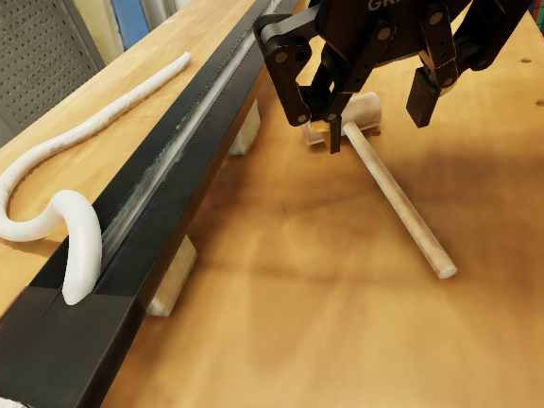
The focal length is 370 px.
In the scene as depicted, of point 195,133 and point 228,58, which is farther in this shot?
point 228,58

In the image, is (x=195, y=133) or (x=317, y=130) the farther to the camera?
(x=195, y=133)

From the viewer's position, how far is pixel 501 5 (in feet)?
0.611

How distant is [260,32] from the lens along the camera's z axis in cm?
18.3

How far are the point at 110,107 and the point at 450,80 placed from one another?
371mm

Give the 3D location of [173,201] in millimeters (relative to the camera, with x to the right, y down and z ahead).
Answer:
(-58, -1, 215)

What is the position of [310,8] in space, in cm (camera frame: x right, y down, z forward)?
(1.8, -9.3, 17.8)

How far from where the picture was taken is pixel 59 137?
1.334 feet

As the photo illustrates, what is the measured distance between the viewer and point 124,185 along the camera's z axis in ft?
0.774

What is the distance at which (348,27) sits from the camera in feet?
0.575

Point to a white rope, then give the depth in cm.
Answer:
(82,218), 19.2 cm

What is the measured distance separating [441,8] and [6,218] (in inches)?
13.78

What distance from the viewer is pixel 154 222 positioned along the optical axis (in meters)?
0.204

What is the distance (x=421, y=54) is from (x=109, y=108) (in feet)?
1.170

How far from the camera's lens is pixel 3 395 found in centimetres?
14.4

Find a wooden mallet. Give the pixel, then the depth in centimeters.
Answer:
[368, 112], 30.6 centimeters

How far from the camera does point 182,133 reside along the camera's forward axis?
0.921 feet

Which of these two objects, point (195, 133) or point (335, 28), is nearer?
point (335, 28)
